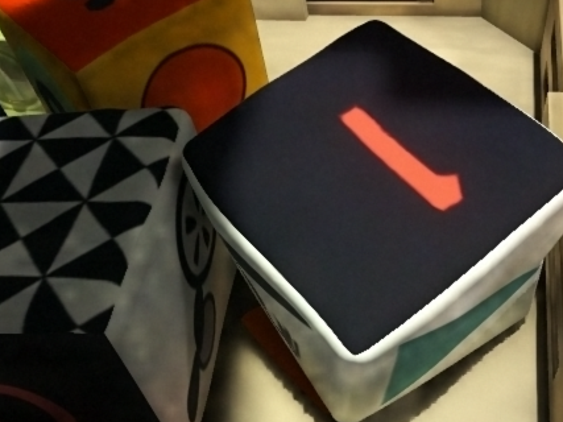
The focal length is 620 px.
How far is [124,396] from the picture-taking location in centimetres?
15.8

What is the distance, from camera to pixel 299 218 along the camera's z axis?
5.84 inches

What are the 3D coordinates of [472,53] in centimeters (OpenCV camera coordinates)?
(9.6, -7.9, 30.5)

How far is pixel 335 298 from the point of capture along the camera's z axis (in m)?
0.137

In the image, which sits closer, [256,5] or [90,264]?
[90,264]

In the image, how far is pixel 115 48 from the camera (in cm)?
22.1

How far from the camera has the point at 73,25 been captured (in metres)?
0.229

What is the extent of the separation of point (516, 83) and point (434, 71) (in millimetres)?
140

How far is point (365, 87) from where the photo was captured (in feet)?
0.542

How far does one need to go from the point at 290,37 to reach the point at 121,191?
7.80 inches

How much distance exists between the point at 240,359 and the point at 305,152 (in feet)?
0.304

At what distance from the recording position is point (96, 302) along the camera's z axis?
0.145 m

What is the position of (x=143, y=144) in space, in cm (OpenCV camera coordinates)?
(-4.0, -1.9, 18.1)

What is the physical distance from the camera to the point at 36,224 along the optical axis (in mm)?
166

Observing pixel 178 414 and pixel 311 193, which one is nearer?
pixel 311 193

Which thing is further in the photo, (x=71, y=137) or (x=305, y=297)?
(x=71, y=137)

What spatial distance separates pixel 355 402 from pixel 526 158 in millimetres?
79
